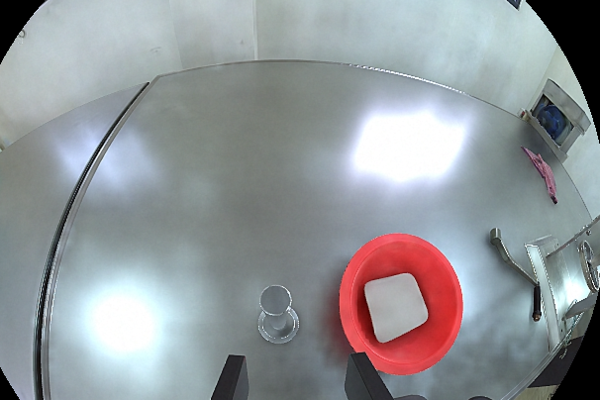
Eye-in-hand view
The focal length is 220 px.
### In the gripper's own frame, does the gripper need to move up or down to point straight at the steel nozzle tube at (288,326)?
down

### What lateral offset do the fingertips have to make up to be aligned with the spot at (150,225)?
left by 232mm

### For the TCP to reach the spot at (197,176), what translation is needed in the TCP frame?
left by 166mm; up by 134mm; forward by 306mm

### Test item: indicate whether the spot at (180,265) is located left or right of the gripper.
left

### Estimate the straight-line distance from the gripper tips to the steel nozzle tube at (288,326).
roughly 177mm

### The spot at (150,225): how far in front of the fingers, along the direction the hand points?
roughly 248mm

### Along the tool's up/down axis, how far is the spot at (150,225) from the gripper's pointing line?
up by 47mm

